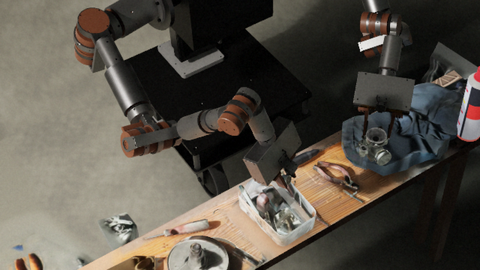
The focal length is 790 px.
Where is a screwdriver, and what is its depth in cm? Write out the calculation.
Location: (199, 224)
Opposite edges: (140, 239), (208, 222)
Apparent span = sqrt((208 - 140)^2 + (239 - 222)^2) = 70 px
Real span: about 17.7 cm
Distance from the camera = focal length * real span / apparent span = 790 * 17.7 / 70 = 199.8 cm
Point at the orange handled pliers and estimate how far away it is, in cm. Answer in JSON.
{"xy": [35, 263], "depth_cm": 264.2}
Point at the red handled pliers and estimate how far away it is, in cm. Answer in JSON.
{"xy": [355, 187], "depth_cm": 205.8}
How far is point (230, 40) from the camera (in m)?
2.825
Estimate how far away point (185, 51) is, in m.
2.713
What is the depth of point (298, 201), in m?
2.038
